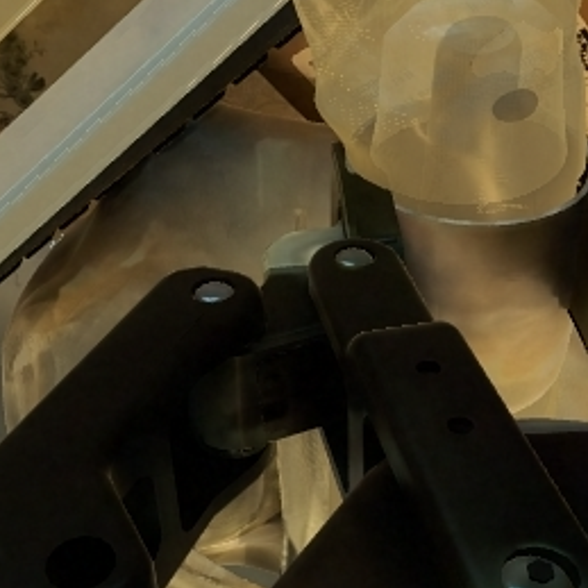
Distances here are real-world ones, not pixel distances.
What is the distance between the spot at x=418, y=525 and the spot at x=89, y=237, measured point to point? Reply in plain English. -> The distance is about 319 millimetres.
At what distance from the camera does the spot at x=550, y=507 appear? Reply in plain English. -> 85 millimetres.
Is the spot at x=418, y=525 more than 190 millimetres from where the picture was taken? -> No.
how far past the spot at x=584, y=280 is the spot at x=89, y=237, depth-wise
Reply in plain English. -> 241 millimetres, approximately.
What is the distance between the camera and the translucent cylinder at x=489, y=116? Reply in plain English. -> About 139 millimetres.
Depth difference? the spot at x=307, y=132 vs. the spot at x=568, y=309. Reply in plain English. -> About 218 millimetres further away.
